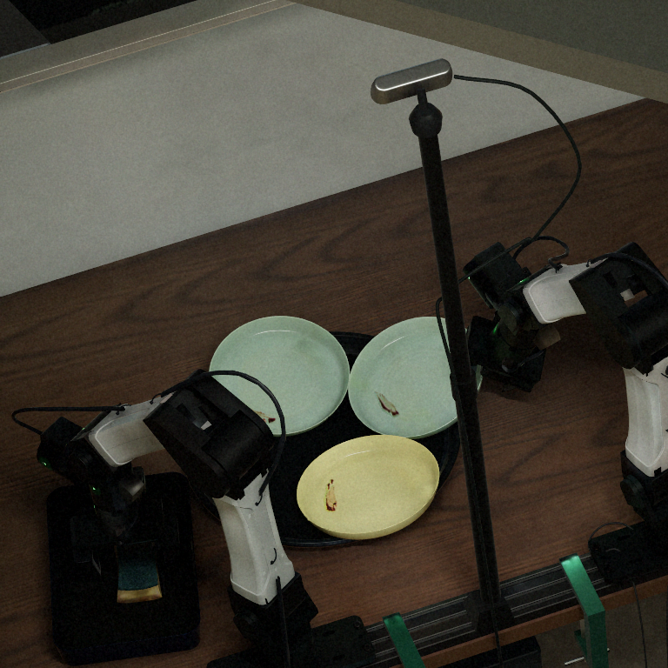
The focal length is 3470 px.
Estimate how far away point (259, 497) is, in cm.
401.7
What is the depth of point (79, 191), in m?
4.648
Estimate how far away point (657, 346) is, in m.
4.041
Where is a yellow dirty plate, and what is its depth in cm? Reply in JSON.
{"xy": [407, 479], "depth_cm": 443.4}
